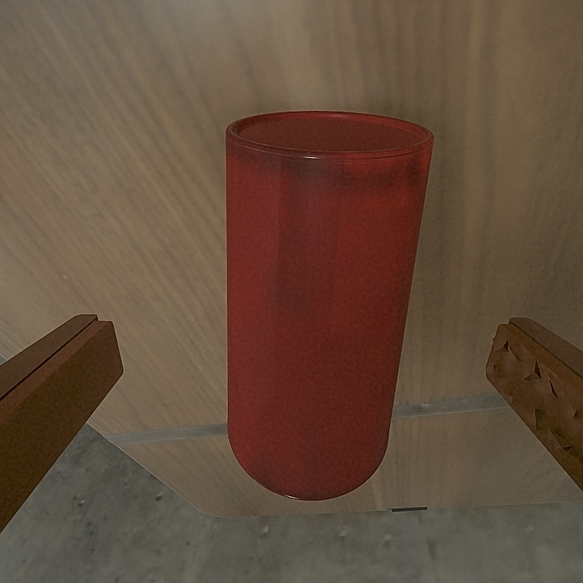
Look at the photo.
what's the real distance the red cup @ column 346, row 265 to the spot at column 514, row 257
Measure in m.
About 0.113 m.
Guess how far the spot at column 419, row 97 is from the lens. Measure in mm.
About 113 mm.
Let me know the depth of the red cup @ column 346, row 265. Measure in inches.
About 3.3 in.
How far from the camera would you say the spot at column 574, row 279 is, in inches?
About 6.4 in.
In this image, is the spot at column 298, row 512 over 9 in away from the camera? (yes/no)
Yes.
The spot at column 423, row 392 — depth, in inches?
About 9.0 in.
